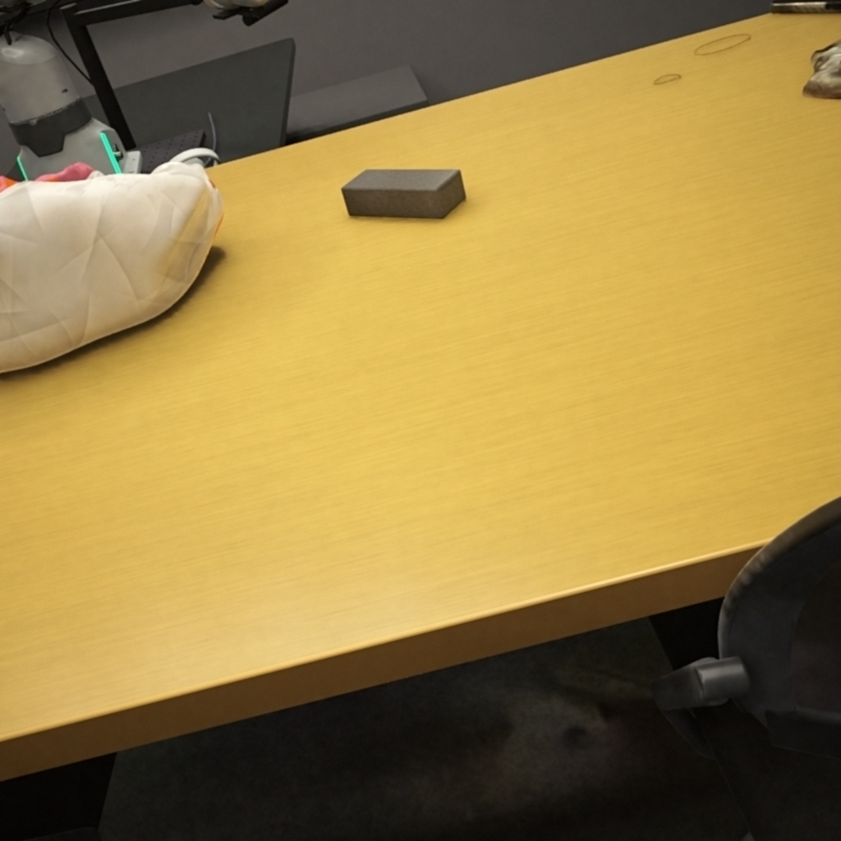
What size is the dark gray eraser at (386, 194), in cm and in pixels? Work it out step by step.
True span: about 12.9 cm
Edge pixels: (342, 194), (465, 194)
Apparent span = 465 - 342 = 123 px
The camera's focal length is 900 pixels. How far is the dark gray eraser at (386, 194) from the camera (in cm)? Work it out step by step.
Distance from the camera = focal length * true span / apparent span = 900 * 12.9 / 123 = 94.4 cm
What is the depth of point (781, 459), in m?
0.505
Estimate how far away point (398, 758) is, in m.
1.585
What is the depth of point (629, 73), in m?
1.128
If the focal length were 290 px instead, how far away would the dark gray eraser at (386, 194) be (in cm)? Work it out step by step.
Distance from the camera = focal length * true span / apparent span = 290 * 12.9 / 123 = 30.4 cm
